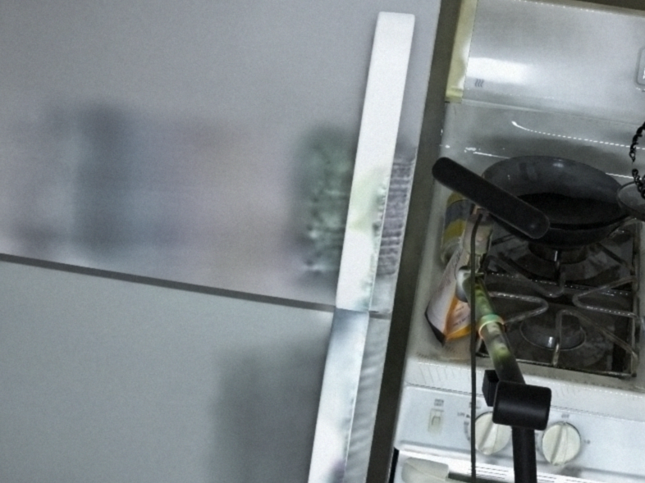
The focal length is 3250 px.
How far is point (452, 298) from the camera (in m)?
4.136
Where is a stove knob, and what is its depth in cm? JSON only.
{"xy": [555, 448], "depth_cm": 412.6}
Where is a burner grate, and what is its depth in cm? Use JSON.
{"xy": [516, 276], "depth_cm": 429.5}
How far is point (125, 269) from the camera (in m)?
3.973
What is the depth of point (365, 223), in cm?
386.8
